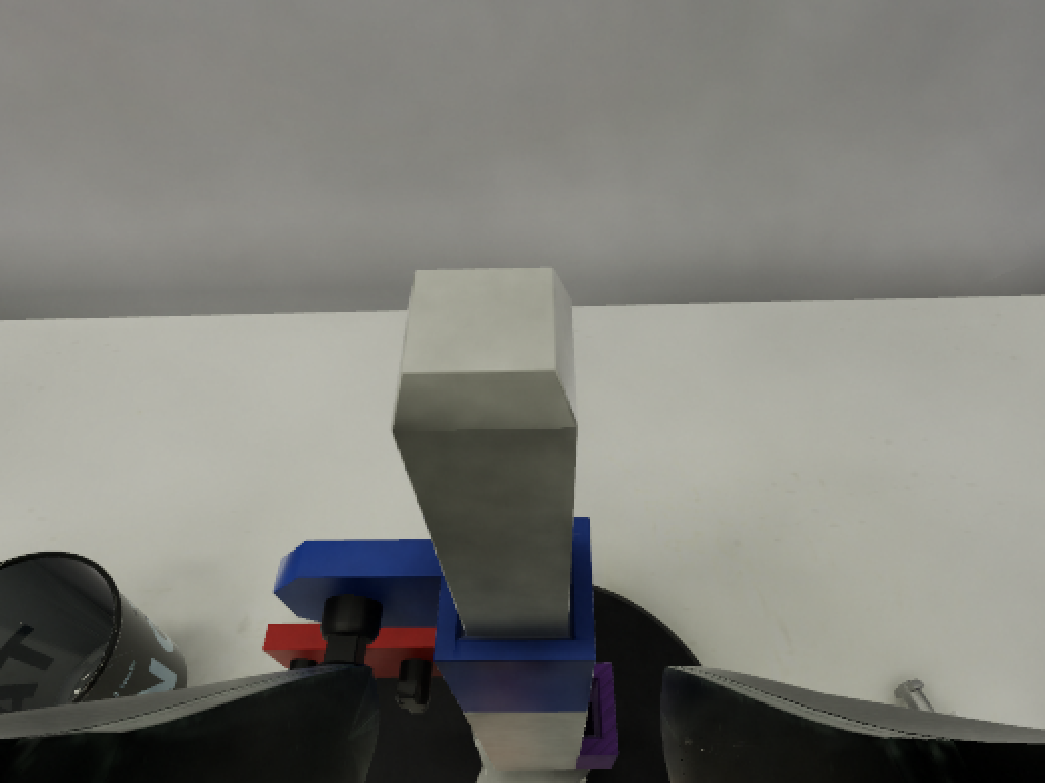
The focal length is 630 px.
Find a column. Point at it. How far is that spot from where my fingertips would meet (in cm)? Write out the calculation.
Where the fingertips would meet: at (526, 662), depth ~ 10.1 cm
Column: at (498, 421), depth ~ 5.9 cm
Ahead = object depth - fingertip depth = 5.9 - 10.1 = -4.2 cm
Right of the fingertips ~ -0.1 cm
Down from the fingertips ~ -3.6 cm
Straight-line distance = sqrt(ahead**2 + right**2 + down**2) = sqrt((-4.2)**2 + (-0.1)**2 + (-3.6)**2) = 5.5 cm
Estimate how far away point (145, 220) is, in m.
0.46
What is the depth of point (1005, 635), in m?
0.36
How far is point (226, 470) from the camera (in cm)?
42.4
